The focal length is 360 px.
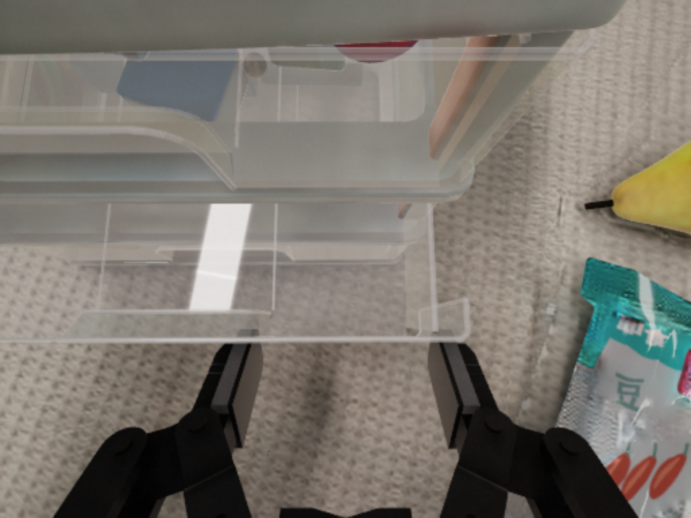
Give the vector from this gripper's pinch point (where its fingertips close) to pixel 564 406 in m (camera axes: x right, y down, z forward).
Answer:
(0.115, 0.043, 0.043)

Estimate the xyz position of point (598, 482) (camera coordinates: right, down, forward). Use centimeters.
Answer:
(6.2, 5.5, 8.9)

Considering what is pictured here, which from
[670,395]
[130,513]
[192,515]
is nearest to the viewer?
[192,515]

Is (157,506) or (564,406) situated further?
(564,406)

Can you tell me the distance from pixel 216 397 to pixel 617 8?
125mm

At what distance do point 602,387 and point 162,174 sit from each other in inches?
8.81

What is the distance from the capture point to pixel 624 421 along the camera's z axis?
182 mm

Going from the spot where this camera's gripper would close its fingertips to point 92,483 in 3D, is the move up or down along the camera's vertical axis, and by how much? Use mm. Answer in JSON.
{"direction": "down", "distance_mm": 20}

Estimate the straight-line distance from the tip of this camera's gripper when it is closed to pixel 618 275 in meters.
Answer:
0.154

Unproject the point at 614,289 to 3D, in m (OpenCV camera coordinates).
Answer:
(0.143, 0.016, 0.191)

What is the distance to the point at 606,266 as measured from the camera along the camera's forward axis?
19.3cm

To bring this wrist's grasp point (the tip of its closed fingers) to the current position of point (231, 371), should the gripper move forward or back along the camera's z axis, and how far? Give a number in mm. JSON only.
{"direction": "back", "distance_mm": 26}

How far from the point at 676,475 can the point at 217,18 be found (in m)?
0.258

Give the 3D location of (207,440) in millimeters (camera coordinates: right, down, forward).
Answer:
(-38, 50, 98)

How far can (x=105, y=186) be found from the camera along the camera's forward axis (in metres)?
0.102

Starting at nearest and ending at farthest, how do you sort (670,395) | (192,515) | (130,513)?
(192,515)
(130,513)
(670,395)

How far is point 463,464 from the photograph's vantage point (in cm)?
9.2

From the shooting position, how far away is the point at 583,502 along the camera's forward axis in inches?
3.33

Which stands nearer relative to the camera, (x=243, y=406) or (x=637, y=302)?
(x=243, y=406)

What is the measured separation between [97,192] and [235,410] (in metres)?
0.076

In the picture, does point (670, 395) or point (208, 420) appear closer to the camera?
point (208, 420)

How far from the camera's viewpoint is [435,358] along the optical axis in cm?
13.8

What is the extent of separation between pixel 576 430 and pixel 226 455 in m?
0.180

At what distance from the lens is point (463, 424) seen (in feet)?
0.358

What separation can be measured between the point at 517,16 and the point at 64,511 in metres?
0.130

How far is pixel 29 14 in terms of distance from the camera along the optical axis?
0.139 ft

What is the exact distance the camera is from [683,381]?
182 mm
